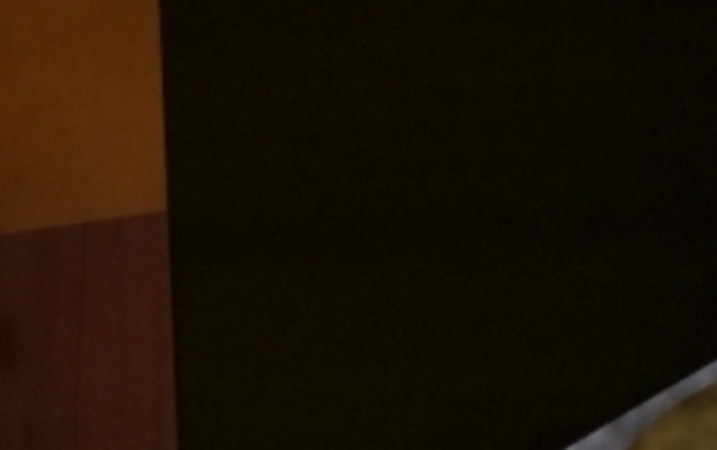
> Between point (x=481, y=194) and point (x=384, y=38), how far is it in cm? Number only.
6.9
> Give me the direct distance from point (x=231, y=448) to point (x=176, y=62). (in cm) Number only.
13.8
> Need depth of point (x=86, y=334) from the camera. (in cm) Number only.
157.3
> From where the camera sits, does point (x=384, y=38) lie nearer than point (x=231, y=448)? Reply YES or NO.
NO.
